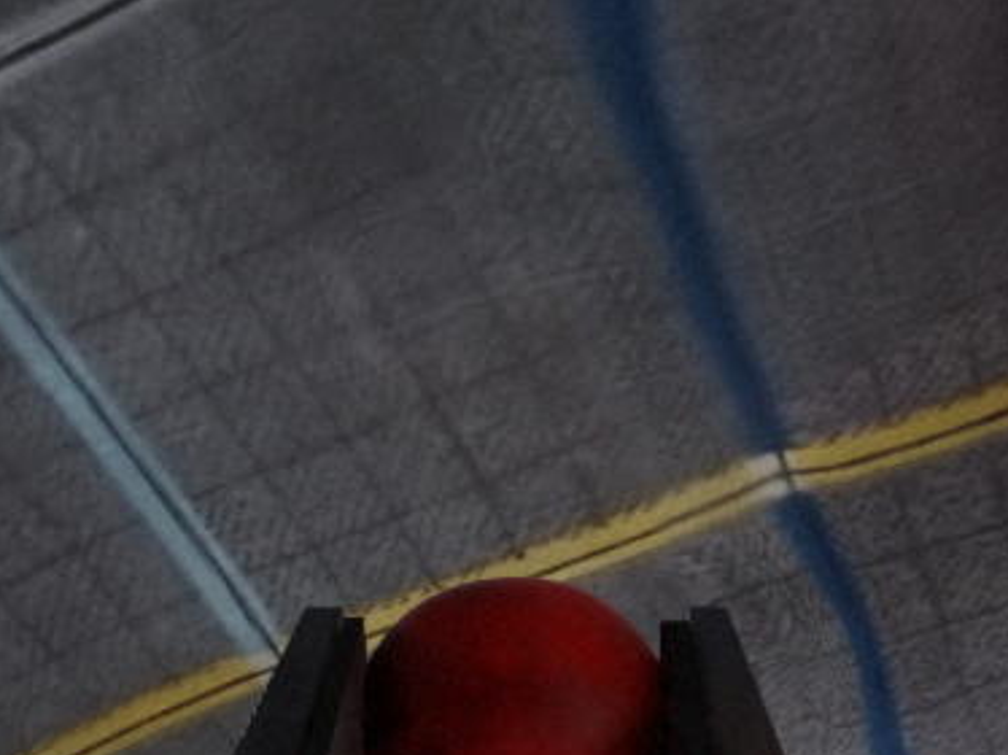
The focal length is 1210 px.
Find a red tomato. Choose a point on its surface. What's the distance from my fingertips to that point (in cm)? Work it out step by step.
Where the fingertips would meet: at (517, 705), depth: about 13.3 cm
Red tomato: at (516, 670), depth: about 11.4 cm
Ahead = object depth - fingertip depth = 11.4 - 13.3 = -1.9 cm
Right of the fingertips: about 0.0 cm
Down from the fingertips: about -0.6 cm
Total distance = sqrt(ahead^2 + right^2 + down^2) = sqrt((-1.9)^2 + 0.0^2 + (-0.6)^2) = 2.0 cm
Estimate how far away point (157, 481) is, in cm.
21.1
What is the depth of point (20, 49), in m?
0.173
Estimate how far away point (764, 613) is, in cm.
22.0
